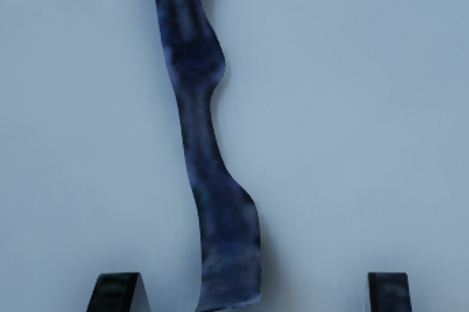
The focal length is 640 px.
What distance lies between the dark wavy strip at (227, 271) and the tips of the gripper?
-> 1.2 centimetres
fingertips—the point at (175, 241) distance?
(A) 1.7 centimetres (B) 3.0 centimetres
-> (B) 3.0 centimetres
